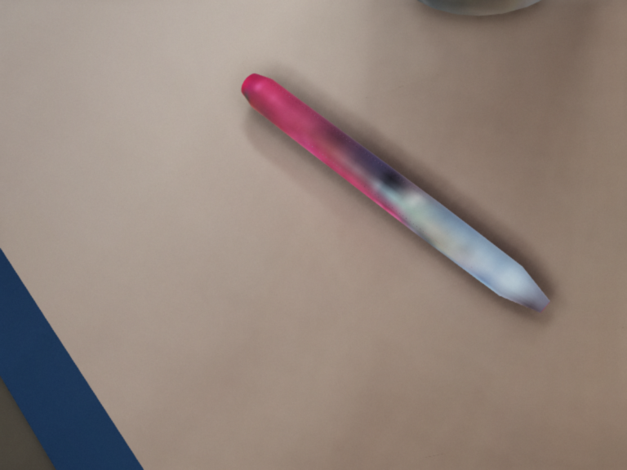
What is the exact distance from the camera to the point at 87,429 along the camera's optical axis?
3.217ft

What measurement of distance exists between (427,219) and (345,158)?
0.03 metres

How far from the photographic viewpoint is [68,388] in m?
1.00

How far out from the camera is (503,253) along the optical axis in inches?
7.11

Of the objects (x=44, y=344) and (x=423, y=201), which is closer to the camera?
(x=423, y=201)

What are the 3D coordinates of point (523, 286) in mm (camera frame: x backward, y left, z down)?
(-176, -56, 14)

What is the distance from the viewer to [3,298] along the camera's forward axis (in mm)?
1064

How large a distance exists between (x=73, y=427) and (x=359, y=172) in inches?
36.55

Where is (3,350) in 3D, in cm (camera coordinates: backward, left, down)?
(-104.3, 49.0, 18.3)

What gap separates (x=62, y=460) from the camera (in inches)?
38.53

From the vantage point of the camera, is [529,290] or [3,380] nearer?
[529,290]

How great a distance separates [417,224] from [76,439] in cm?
93.4

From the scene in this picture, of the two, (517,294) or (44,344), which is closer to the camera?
(517,294)

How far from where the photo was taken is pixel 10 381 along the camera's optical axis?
102.8cm

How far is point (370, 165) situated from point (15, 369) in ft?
3.26

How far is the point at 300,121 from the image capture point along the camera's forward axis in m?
0.20

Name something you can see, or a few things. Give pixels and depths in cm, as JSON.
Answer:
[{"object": "pen", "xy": [380, 188], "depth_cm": 19.0}]

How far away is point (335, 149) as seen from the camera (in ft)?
0.64
